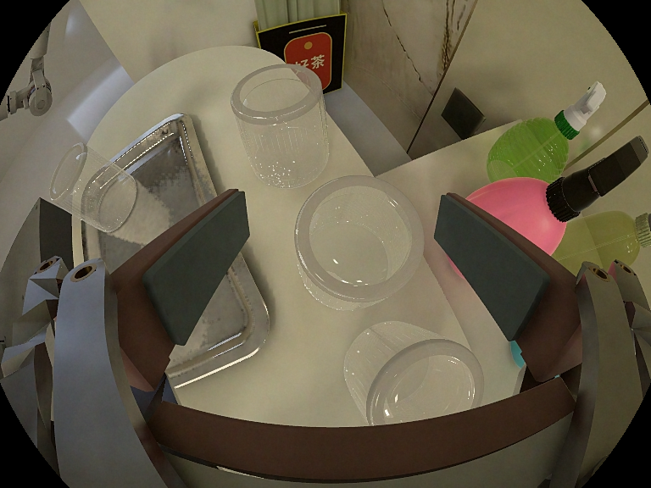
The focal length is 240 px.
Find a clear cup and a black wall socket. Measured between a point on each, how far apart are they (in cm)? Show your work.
Clear cup: at (343, 231), depth ≈ 12.5 cm
Black wall socket: at (468, 118), depth ≈ 40.1 cm
Offset in the image plane ≈ 38.6 cm
Depth offset = 40.1 - 12.5 = 27.6 cm
Total distance = sqrt(offset in the image plane^2 + depth offset^2) = sqrt(38.6^2 + 27.6^2) = 47.5 cm
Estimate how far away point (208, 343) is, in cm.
19.2
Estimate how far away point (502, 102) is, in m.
0.309
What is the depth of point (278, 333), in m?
0.197
